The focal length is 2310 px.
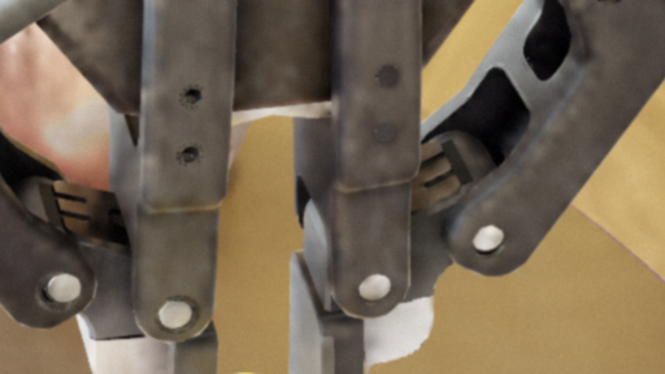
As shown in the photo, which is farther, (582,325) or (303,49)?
(582,325)

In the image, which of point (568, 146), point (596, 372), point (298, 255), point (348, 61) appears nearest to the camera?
point (348, 61)

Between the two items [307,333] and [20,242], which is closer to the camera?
[20,242]

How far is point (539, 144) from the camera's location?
33.8 cm

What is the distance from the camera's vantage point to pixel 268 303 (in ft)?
2.457

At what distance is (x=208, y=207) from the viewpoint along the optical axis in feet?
1.068

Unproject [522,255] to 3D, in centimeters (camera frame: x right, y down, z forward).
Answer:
(2.8, 1.0, 34.7)

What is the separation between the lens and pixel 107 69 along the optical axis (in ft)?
1.036

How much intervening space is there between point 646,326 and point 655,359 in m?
0.018

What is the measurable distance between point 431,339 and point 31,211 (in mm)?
409

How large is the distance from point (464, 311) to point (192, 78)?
0.447 meters

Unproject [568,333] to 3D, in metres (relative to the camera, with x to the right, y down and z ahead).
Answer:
(0.076, 0.047, 0.743)

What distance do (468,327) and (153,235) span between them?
42.1cm

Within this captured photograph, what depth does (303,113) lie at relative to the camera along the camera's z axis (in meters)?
0.329

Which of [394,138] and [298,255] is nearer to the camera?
[394,138]

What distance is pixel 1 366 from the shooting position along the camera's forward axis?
71.0 centimetres

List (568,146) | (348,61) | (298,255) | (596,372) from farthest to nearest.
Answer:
(596,372), (298,255), (568,146), (348,61)

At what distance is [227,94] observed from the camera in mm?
315

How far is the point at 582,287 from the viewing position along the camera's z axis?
2.518 feet

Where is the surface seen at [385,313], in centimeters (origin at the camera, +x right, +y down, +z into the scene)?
(0.8, 1.9, 34.7)

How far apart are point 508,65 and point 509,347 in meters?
0.390

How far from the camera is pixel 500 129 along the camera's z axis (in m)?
0.361

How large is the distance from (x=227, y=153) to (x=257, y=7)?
0.021 metres
